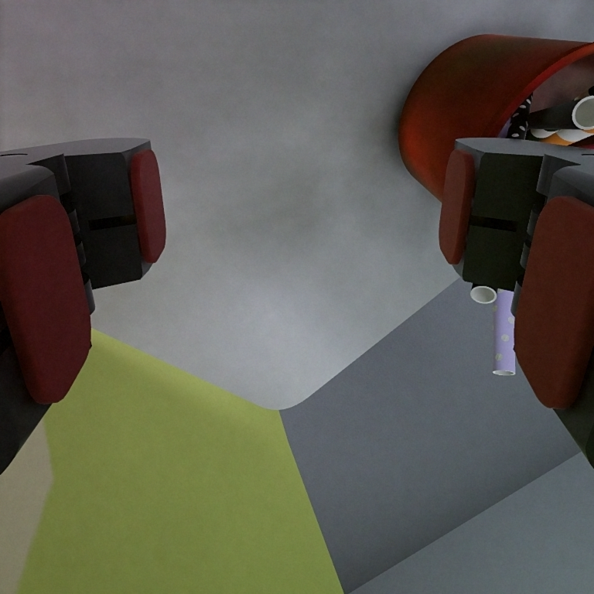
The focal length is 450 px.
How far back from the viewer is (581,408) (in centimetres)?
7.0

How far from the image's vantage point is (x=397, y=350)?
1.585 m

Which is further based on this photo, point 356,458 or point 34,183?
point 356,458

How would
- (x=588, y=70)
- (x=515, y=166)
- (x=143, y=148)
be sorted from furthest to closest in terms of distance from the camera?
(x=588, y=70) > (x=143, y=148) > (x=515, y=166)

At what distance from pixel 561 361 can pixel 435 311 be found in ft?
4.936

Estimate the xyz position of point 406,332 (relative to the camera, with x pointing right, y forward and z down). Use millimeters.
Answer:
(376, 1539, 121)

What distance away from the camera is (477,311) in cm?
157.5

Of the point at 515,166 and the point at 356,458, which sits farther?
the point at 356,458

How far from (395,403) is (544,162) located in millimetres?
1764

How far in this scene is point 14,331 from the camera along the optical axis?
6.8 cm

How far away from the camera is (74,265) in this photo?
0.291 ft

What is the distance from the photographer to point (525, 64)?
0.192 m

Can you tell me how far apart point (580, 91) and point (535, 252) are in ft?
0.738

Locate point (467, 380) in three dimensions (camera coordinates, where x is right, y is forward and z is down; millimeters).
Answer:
(693, 1820, 341)

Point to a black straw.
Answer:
(581, 119)

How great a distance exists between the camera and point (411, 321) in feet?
4.961

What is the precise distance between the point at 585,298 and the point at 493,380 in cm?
199.3

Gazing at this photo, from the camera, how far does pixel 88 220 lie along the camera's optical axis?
124 millimetres
